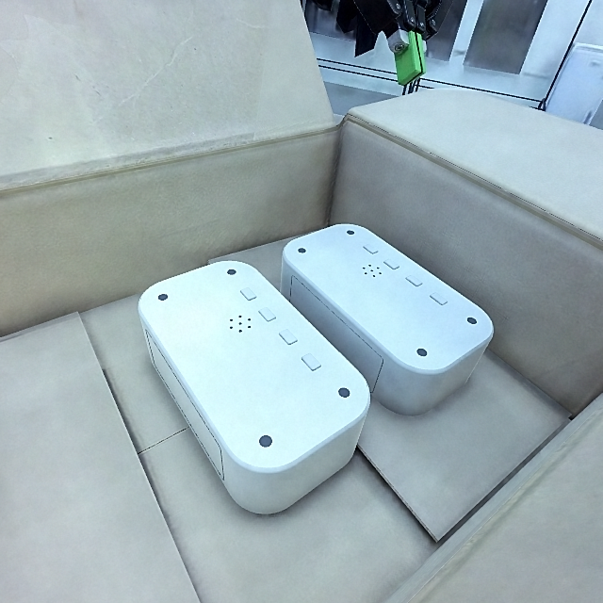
- Let me know the depth of the small white clock @ (234, 400).
[1] 127 mm
[2] 186 mm
- 2
- How far is it from the small white clock @ (234, 400) over to pixel (297, 539)?
[1] 71 mm
[2] 47 mm
[3] 31 mm
[4] 108 mm
- 1
- I want to know how far pixel (465, 413) is from the camera.
[1] 241 mm
[2] 35 mm
[3] 67 mm
[4] 127 mm
- 1
- Range to pixel (483, 145)?
[1] 2103 mm
[2] 1062 mm
[3] 537 mm
[4] 271 mm
- 4
- Give the depth of pixel (521, 408) relative to the camera.
[1] 116 mm
[2] 249 mm
- 2
- If you measured from the camera, would pixel (20, 424) or pixel (405, 120) be closer?
[1] pixel (20, 424)
[2] pixel (405, 120)
- 1
- Can you tell if pixel (111, 57) is closer to the camera than pixel (297, 539)?
[1] No
[2] Yes
- 1
- Estimate the true distance between pixel (483, 145) and pixel (465, 413).
[1] 173 mm
[2] 379 mm
- 1
